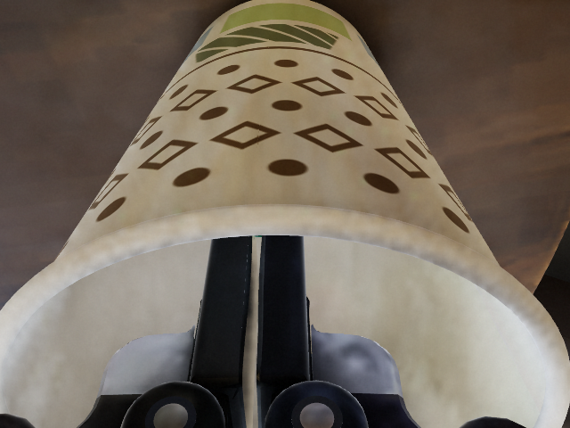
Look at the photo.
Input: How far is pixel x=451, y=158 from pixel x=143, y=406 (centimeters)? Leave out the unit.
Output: 15.0
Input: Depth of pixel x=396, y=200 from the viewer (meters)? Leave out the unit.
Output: 0.072
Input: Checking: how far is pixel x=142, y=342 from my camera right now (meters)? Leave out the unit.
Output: 0.080
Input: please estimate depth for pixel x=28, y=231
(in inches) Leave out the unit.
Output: 8.4
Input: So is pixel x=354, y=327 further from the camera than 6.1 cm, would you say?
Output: Yes.
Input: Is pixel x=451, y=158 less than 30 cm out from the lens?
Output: Yes.
